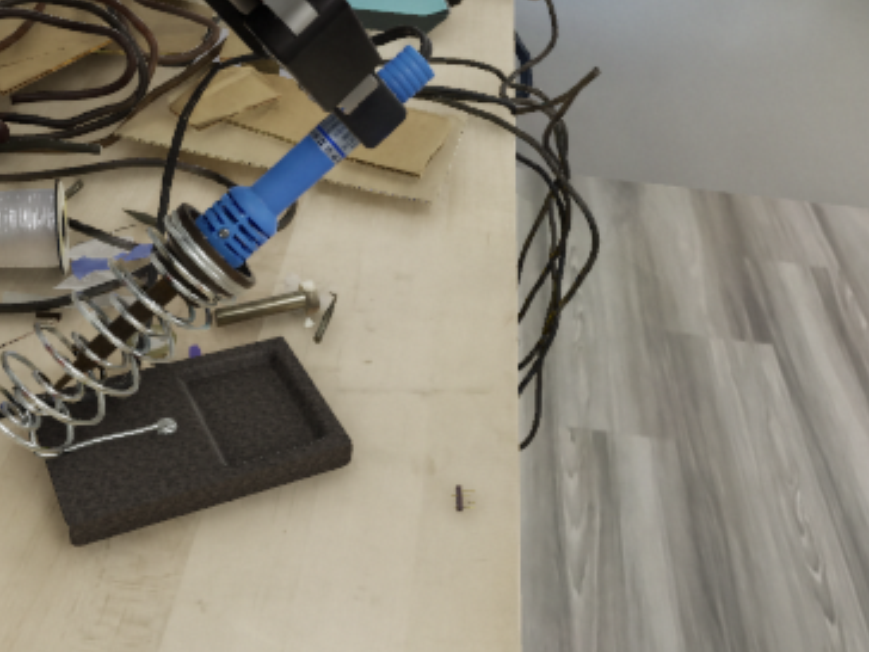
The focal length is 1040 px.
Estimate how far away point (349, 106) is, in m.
0.375
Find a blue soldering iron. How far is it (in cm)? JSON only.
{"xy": [251, 218], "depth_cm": 40.3}
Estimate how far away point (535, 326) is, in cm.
214.4
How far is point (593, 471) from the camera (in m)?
1.809
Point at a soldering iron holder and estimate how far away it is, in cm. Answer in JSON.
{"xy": [225, 402], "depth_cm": 48.3}
